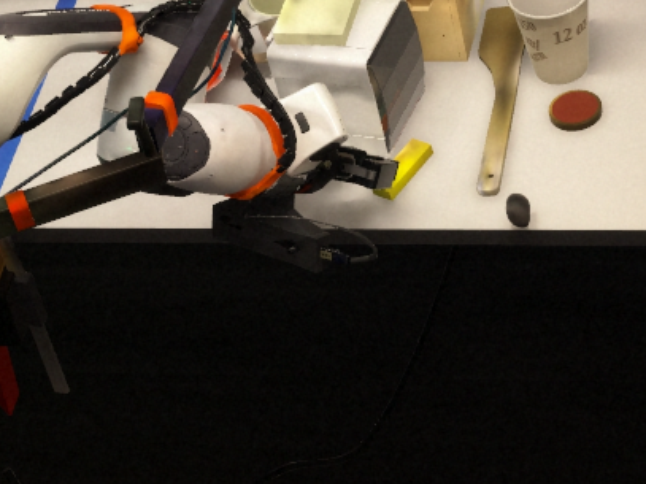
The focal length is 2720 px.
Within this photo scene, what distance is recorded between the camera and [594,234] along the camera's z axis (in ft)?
9.087

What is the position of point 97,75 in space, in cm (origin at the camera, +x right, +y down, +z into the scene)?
(-21.3, -15.7, 256.4)

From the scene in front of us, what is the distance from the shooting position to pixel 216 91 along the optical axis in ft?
9.956

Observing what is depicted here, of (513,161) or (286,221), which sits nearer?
(286,221)

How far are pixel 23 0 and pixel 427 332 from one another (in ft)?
2.762

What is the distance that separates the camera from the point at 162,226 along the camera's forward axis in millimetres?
2894

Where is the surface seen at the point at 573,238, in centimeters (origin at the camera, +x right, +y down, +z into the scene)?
(25.6, -0.3, 278.2)

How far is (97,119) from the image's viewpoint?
3039mm

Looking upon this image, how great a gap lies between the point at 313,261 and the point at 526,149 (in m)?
0.318

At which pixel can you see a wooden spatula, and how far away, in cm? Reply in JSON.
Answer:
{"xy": [494, 49], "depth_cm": 298.4}

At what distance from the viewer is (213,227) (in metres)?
2.742

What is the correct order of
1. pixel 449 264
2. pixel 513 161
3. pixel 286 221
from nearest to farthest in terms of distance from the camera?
pixel 286 221 < pixel 513 161 < pixel 449 264

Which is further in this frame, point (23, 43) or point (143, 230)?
point (143, 230)

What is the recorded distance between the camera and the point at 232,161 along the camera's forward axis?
2568 mm

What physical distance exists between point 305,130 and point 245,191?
0.083 meters

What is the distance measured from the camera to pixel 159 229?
2.894 metres

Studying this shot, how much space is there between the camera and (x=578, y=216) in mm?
2782

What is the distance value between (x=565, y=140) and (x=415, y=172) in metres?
0.162

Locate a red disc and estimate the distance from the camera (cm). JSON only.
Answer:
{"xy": [588, 103], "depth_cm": 288.8}
